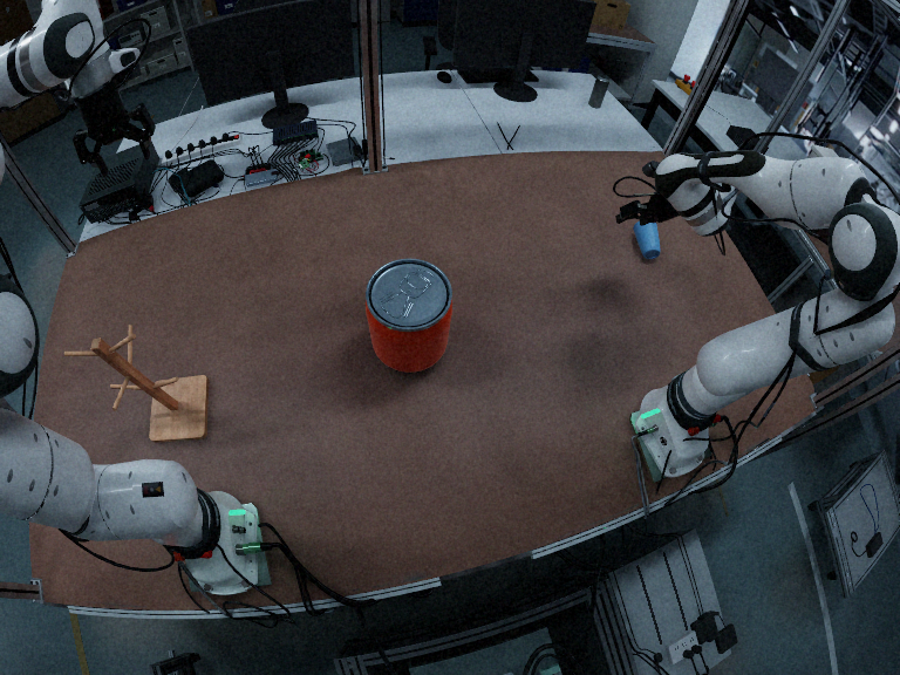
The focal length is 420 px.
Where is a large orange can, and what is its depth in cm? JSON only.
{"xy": [421, 313], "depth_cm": 78.2}
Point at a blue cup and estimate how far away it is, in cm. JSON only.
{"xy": [645, 240], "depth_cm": 114.4}
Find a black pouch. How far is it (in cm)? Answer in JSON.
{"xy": [197, 182], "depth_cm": 115.3}
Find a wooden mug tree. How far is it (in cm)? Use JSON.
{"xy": [181, 395], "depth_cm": 84.4}
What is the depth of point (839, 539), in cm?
117.0
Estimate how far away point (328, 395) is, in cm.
90.0
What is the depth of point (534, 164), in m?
1.349
